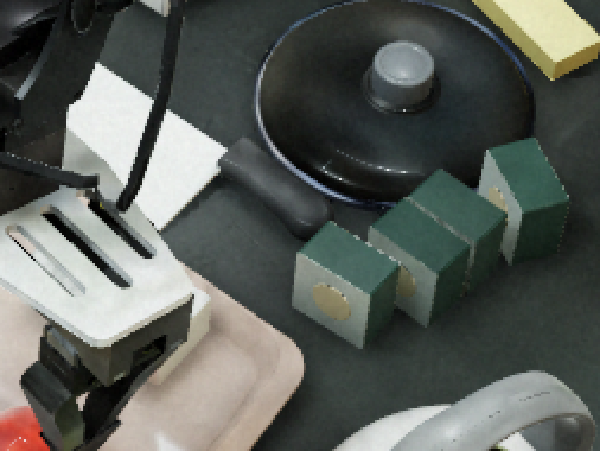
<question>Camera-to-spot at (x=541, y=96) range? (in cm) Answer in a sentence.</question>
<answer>It's about 101.7 centimetres away.</answer>
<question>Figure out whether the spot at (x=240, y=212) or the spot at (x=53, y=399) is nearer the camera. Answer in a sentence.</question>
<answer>The spot at (x=53, y=399) is closest.</answer>
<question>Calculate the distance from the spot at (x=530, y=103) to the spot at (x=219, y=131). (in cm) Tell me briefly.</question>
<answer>~13.6 centimetres</answer>
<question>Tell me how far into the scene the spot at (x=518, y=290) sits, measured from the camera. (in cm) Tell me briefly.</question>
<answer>About 94.9 centimetres from the camera.</answer>
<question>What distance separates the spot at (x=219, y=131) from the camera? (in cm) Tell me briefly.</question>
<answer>Close to 99.3 centimetres.</answer>
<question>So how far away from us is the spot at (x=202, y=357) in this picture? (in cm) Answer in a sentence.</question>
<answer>The spot at (x=202, y=357) sits about 91.4 centimetres away.</answer>
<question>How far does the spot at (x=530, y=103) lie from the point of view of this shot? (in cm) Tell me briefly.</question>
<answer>About 100.6 centimetres from the camera.</answer>
